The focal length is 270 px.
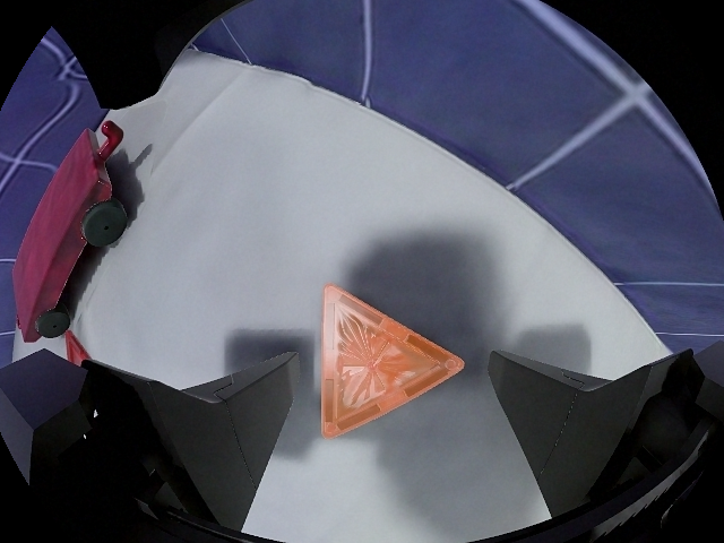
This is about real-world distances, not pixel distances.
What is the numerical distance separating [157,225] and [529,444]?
209 mm

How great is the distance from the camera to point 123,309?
0.124 metres

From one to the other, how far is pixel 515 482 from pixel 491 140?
7.20 inches

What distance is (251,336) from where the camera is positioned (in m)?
0.121

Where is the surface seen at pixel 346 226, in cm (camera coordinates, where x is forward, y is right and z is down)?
(12.7, -0.7, -2.1)

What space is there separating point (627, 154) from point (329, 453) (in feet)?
0.557

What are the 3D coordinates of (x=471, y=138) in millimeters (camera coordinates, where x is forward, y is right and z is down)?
(121, 56, -68)

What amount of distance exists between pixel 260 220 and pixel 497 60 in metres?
0.125

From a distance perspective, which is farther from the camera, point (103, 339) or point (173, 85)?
point (173, 85)

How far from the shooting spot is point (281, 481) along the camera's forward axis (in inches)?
4.27

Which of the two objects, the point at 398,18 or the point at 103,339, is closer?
the point at 398,18

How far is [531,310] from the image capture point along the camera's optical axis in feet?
0.389

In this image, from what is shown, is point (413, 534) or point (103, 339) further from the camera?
point (103, 339)

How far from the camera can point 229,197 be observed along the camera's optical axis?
5.18 inches

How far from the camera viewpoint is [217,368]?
0.118 meters

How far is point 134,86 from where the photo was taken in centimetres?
1.0

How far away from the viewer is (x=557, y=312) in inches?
4.63
